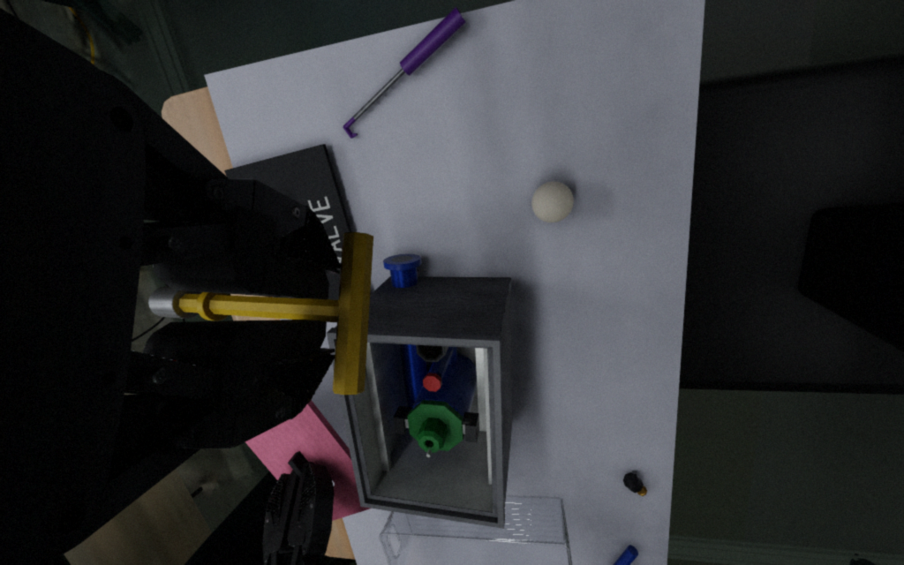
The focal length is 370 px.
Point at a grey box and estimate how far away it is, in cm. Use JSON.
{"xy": [464, 357], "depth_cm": 46.8}
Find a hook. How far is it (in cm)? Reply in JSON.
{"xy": [425, 48], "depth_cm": 35.0}
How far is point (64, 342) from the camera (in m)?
0.059
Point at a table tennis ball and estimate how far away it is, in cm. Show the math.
Position in the image: (554, 196)
Edges: (531, 202), (573, 202)
Size in the image = 573 - 531 = 42 px
Actual size ≈ 3.9 cm
Depth = focal length * actual size / size in the image = 370 * 3.9 / 42 = 34.4 cm
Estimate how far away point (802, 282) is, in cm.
63.2
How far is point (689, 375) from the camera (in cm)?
74.0
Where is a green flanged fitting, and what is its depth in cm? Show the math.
Position in the image: (444, 420)
Edges: (416, 440), (455, 410)
Size in the image = sqrt((455 - 416)^2 + (440 - 410)^2) = 49 px
Actual size ≈ 4.8 cm
Depth = focal length * actual size / size in the image = 370 * 4.8 / 49 = 36.2 cm
